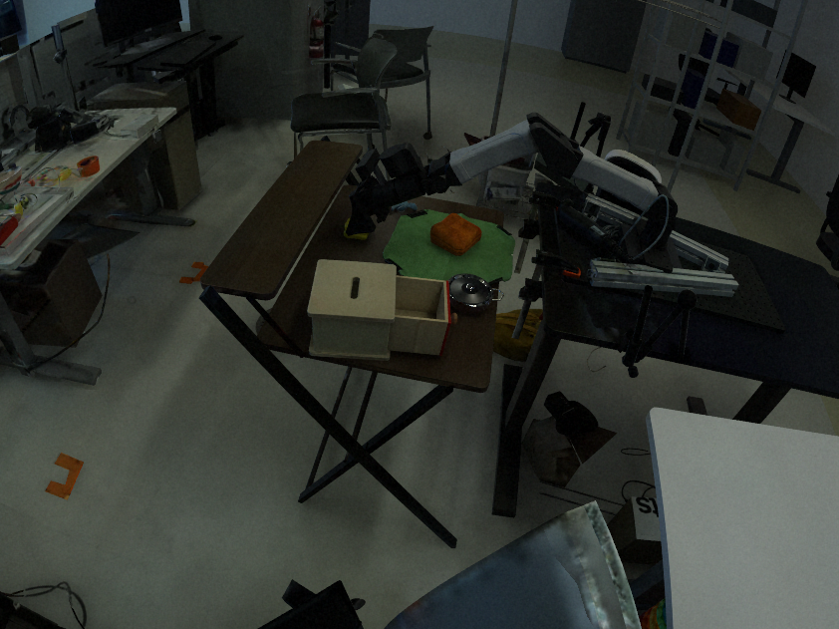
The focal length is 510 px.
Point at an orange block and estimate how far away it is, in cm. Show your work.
Position in the image: (467, 233)
Edges: (435, 223), (473, 245)
Size in pixels = √((473 − 435)² + (245 − 223)²) = 44 px
Actual size ≈ 10.1 cm
Distance from the camera = focal length × actual size ÷ size in pixels = 510 × 10.1 ÷ 44 = 117.1 cm
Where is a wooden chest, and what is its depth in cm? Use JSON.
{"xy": [390, 320], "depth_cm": 86.2}
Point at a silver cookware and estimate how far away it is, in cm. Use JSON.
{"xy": [469, 284], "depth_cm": 104.4}
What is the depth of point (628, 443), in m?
1.69
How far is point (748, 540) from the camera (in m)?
0.69
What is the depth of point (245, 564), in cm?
130.6
